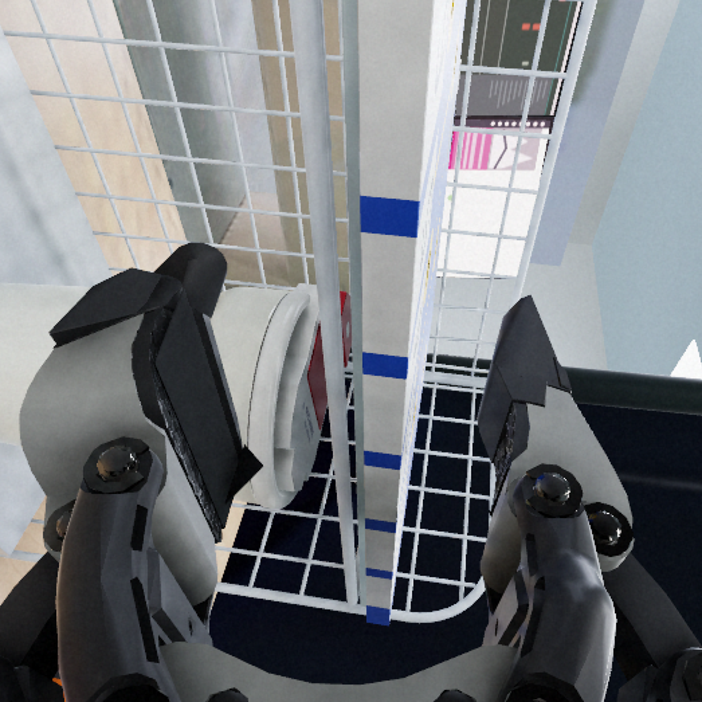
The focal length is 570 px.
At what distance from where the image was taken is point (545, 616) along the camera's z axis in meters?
0.06

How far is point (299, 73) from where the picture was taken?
0.293 feet

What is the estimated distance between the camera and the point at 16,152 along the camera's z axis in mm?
268

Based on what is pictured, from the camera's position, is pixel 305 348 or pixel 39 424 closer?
pixel 39 424

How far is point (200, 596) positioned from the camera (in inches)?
4.17

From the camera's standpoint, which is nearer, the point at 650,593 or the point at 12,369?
the point at 650,593

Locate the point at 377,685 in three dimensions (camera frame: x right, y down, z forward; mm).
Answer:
(3, 39, 65)

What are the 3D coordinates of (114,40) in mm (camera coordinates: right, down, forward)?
(-98, -128, 248)

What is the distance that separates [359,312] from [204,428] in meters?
0.04

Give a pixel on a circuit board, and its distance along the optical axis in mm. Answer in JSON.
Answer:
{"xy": [395, 329], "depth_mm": 81}

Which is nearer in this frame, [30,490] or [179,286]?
[179,286]

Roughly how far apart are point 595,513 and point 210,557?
2.69 inches

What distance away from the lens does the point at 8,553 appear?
28.7cm

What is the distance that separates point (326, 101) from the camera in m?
0.09

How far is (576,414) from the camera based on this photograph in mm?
102

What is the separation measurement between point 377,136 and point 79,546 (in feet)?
0.19

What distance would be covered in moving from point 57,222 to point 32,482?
0.13 m

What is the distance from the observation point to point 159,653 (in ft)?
0.21
